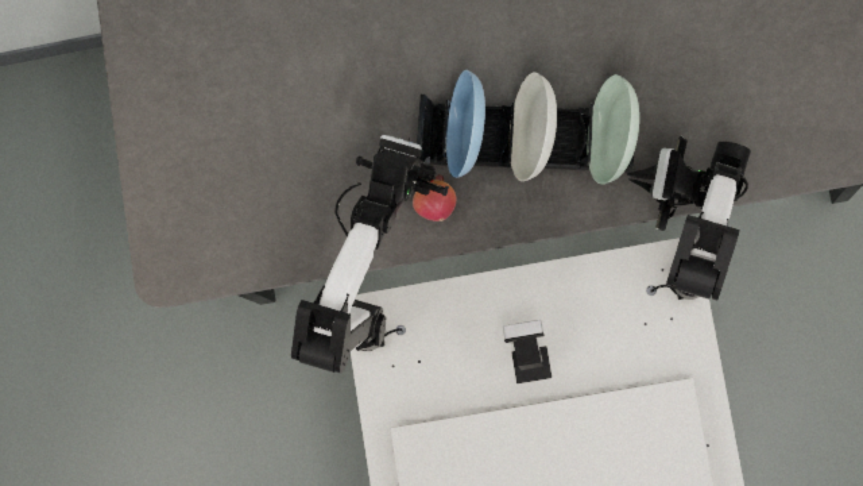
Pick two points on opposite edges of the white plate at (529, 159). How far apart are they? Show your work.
Actual size ~ 19.7 cm
Edge pixels: (531, 177), (537, 73)
Size in pixels = sqrt((537 - 531)**2 + (177 - 73)**2) = 104 px
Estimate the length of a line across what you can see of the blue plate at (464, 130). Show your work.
Actual size ~ 18.8 cm
Edge pixels: (460, 176), (471, 71)
Size in pixels = sqrt((471 - 460)**2 + (176 - 71)**2) = 106 px
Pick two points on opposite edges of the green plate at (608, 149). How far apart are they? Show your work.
Actual size ~ 19.9 cm
Edge pixels: (612, 182), (618, 75)
Size in pixels = sqrt((618 - 612)**2 + (182 - 75)**2) = 107 px
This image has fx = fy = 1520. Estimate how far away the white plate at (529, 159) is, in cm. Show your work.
Distance from the camera = focal length * actual size / size in pixels = 1520 * 19.7 / 104 = 287.9 cm
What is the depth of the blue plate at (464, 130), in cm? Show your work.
Distance from the camera = focal length * actual size / size in pixels = 1520 * 18.8 / 106 = 269.6 cm
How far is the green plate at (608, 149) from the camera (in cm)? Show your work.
Distance from the camera = focal length * actual size / size in pixels = 1520 * 19.9 / 107 = 282.7 cm
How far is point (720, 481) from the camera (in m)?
2.719
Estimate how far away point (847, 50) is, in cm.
279.1
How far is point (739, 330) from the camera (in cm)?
348.6
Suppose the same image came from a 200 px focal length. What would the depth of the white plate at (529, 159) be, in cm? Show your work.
Distance from the camera = focal length * actual size / size in pixels = 200 * 19.7 / 104 = 37.9 cm
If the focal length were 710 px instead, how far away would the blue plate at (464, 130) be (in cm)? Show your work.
Distance from the camera = focal length * actual size / size in pixels = 710 * 18.8 / 106 = 125.9 cm
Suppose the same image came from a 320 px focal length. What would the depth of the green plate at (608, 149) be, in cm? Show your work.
Distance from the camera = focal length * actual size / size in pixels = 320 * 19.9 / 107 = 59.5 cm
